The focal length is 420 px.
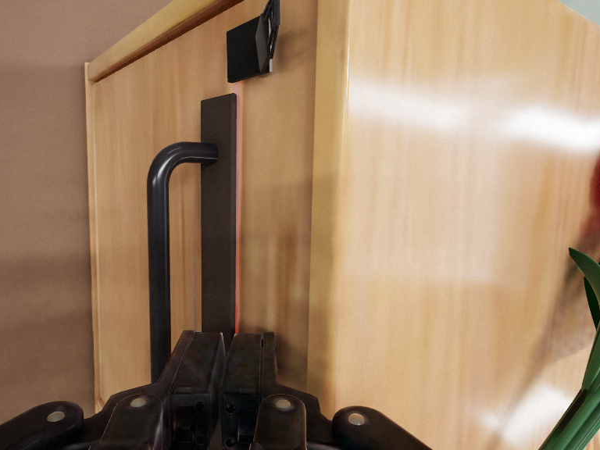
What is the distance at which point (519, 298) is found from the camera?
8.70 inches

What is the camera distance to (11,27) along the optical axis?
0.336m

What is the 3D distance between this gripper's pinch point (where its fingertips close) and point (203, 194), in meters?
0.078

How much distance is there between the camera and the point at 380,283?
150 millimetres

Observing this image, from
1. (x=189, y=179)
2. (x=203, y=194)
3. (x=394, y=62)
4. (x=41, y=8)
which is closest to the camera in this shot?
(x=394, y=62)

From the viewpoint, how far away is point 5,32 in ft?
1.096

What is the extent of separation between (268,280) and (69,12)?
342 millimetres

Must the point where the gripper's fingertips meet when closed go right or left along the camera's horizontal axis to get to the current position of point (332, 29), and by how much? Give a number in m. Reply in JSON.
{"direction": "right", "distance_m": 0.038}

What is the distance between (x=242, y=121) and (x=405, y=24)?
7.3cm

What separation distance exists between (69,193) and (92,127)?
6.4cm

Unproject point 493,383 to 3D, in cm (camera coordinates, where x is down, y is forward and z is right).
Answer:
(7.8, 21.4, 9.4)

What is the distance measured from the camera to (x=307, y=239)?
15.1 centimetres

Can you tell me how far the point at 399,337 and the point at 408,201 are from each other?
1.99 inches

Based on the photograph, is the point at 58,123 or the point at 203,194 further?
the point at 58,123

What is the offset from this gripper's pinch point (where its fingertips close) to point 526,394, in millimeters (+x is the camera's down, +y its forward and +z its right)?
(41, 76, 153)

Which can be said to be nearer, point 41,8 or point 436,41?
point 436,41

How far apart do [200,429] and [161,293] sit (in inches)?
2.78

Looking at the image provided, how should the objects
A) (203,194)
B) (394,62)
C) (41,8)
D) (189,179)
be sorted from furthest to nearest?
(41,8) → (189,179) → (203,194) → (394,62)

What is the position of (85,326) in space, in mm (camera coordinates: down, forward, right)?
(99, 401, -210)

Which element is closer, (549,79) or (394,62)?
(394,62)

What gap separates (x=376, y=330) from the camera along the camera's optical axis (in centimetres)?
15.2

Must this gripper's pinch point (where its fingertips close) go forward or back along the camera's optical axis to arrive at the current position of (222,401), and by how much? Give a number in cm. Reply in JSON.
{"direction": "back", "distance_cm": 4.4}

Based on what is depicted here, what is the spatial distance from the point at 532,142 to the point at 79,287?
38.4 centimetres

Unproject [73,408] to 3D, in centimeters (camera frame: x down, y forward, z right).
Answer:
(4.6, 10.2, -5.7)

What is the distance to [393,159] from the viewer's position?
0.146 meters

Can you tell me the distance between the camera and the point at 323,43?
0.438 ft

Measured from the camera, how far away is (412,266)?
0.161 m
